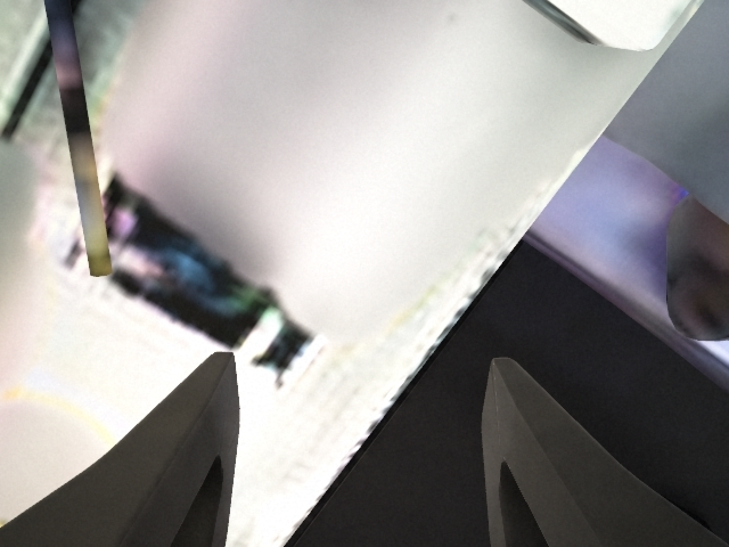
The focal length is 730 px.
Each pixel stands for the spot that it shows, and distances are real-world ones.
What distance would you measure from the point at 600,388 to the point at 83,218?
0.645 m

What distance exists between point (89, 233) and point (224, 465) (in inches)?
1.93

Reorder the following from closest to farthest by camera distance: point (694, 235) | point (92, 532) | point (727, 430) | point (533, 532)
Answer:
point (92, 532) → point (533, 532) → point (694, 235) → point (727, 430)

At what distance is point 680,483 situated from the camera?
735 millimetres

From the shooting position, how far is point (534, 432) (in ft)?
0.268

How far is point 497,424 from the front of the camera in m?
0.101

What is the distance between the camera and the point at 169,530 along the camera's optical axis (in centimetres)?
7.4

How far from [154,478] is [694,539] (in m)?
0.049

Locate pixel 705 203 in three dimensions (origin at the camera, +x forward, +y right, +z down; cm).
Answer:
(26.3, 12.3, -2.5)

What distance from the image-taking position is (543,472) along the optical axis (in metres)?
0.078

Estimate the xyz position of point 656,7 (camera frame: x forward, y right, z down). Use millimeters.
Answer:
(89, 36, -33)

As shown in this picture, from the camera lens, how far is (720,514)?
74.9 cm

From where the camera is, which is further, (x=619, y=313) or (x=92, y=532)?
(x=619, y=313)

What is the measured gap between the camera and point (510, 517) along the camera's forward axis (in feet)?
0.315

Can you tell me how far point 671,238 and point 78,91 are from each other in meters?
0.308

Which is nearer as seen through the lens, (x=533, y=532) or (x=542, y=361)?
(x=533, y=532)

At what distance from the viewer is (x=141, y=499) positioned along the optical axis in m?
0.066
